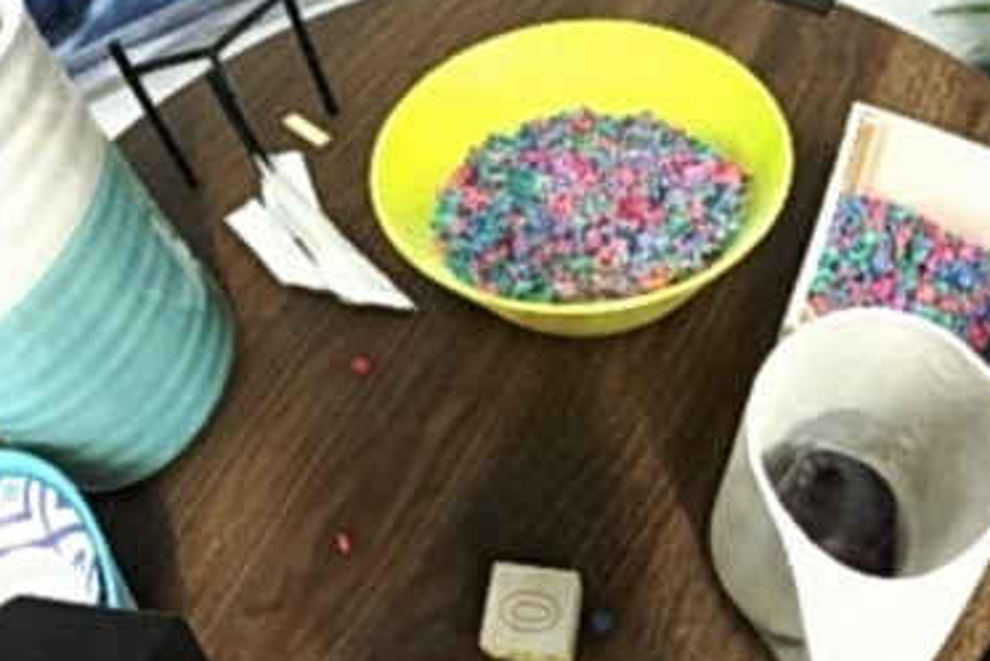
the cube at [513, 611] how wide 31 millimeters.
i need the depth for the white mug at [943, 455] 217 millimeters.
